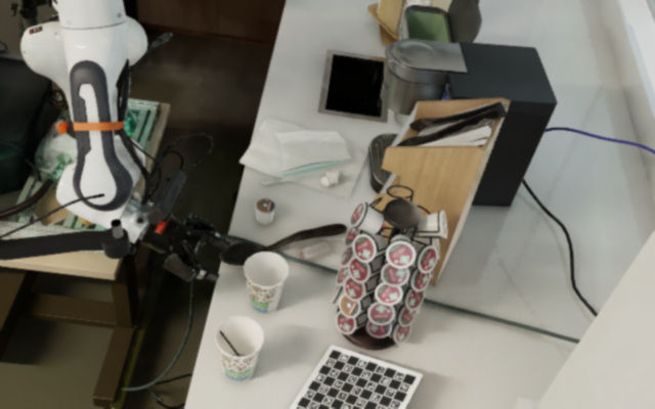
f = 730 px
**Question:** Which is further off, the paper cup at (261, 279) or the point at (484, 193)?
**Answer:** the point at (484, 193)

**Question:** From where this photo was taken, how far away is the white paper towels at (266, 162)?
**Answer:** about 1.78m

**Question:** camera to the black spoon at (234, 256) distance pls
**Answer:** about 1.57m

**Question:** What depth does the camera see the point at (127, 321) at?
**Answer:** about 2.26m

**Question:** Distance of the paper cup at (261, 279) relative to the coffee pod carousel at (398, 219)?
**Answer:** about 0.39m

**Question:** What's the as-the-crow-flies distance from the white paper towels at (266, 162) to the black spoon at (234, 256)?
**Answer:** about 0.31m

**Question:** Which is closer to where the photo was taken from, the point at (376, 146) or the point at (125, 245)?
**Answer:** the point at (125, 245)

